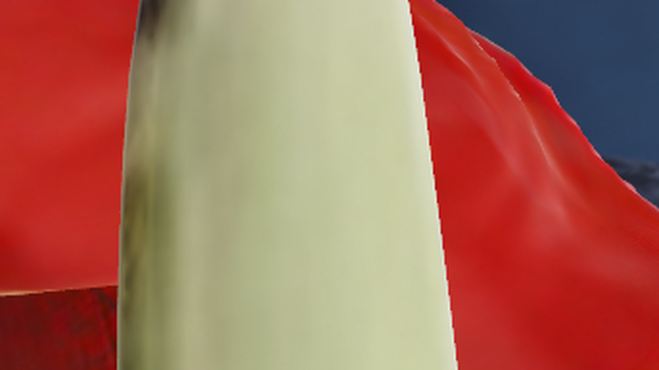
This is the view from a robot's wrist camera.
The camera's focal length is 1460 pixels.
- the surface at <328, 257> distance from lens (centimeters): 10.1
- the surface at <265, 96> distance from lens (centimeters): 10.4
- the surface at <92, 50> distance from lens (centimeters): 17.4
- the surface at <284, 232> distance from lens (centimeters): 10.1
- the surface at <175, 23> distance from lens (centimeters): 10.6
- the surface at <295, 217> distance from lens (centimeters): 10.2
